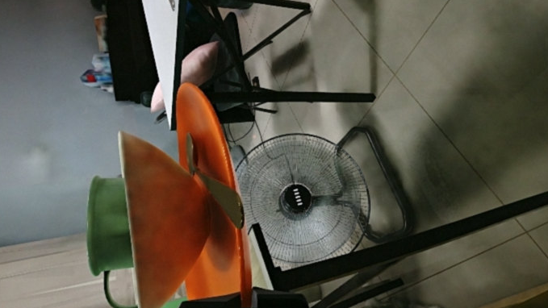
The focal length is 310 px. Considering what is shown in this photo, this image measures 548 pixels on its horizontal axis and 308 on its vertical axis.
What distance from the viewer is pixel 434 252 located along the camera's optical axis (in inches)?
40.40

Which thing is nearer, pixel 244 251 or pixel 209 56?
pixel 244 251

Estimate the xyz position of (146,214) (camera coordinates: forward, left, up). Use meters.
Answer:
(0.215, 0.090, -0.042)

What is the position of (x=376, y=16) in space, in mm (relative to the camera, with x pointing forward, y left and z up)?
(1153, -366, 494)

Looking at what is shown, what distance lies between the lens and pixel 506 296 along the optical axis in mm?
845

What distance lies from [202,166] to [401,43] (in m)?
0.983

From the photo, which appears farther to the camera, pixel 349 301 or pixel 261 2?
pixel 261 2

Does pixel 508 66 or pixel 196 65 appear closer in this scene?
pixel 508 66

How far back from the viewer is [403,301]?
44.96 inches

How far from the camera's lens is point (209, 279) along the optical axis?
31.4 cm

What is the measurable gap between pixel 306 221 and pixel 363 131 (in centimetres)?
43.1

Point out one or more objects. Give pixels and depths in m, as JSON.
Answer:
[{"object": "floor fan", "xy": [332, 222], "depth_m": 1.072}, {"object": "bowl", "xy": [182, 231], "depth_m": 0.241}, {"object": "spoon", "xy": [231, 206], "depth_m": 0.167}]

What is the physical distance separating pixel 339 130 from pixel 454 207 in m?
0.577

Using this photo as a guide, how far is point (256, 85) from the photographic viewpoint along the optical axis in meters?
2.106

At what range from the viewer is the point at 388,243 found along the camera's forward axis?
0.483 metres

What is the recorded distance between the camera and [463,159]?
3.001 ft

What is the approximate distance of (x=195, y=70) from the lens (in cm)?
137.7

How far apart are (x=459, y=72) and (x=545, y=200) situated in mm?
406
